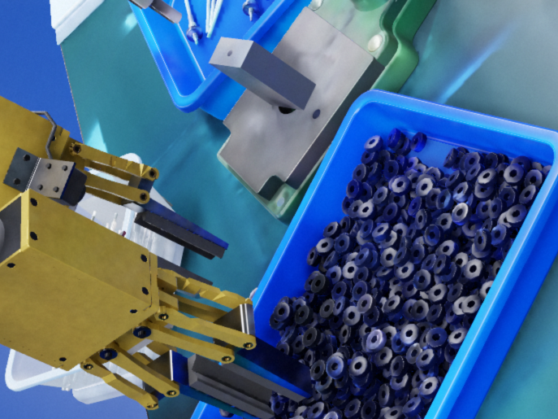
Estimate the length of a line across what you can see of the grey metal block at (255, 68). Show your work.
Physical size ≈ 8.0 cm
Edge pixels: (217, 43), (306, 102)
Size in the image = sqrt((306 - 217)^2 + (102 - 43)^2) = 107 px
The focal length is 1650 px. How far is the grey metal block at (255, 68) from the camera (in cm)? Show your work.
Distance from the camera = focal length * physical size / size in the image = 1650 * 8.0 / 107 = 123.4 cm
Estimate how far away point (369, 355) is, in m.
1.110
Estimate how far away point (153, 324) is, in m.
0.954
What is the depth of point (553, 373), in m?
1.012
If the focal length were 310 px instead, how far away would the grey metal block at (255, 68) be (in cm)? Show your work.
Distance from the camera = focal length * physical size / size in the image = 310 * 8.0 / 107 = 23.2 cm
